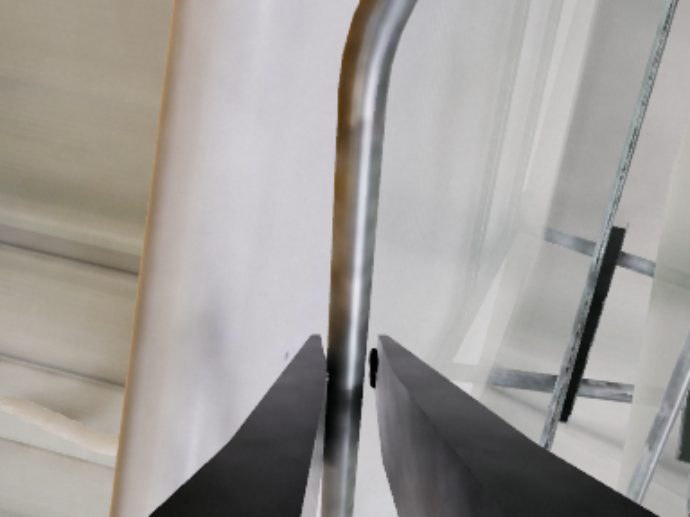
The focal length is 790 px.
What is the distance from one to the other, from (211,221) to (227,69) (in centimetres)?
3.0

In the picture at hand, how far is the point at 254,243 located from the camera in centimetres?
16.6

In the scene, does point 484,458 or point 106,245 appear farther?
point 106,245

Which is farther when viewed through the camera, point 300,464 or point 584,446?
point 584,446

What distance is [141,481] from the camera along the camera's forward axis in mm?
176

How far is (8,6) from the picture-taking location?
677mm

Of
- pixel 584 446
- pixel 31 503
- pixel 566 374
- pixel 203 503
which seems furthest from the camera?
pixel 31 503

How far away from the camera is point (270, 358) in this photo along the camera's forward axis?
7.60 inches

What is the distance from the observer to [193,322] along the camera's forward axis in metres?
0.16

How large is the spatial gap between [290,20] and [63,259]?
2.082 feet

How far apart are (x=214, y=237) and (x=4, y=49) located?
628mm

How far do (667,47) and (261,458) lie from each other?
561 mm

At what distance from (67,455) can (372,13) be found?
29.85 inches

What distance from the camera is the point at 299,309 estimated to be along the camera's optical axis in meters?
0.20

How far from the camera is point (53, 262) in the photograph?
73.2 cm

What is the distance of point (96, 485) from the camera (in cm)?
74.8

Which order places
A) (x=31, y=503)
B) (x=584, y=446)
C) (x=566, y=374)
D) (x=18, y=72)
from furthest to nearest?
(x=31, y=503) → (x=18, y=72) → (x=584, y=446) → (x=566, y=374)

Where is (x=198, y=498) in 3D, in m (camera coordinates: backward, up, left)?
(-0.077, -0.024, 0.015)

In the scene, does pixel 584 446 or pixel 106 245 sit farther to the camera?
pixel 106 245

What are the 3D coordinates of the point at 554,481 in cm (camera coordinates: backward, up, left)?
(-8.3, -2.3, -2.1)

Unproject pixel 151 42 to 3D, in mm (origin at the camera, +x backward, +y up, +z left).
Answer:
(-673, 188, 168)

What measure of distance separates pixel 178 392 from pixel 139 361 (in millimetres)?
11

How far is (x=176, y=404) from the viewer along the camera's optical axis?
0.17 meters
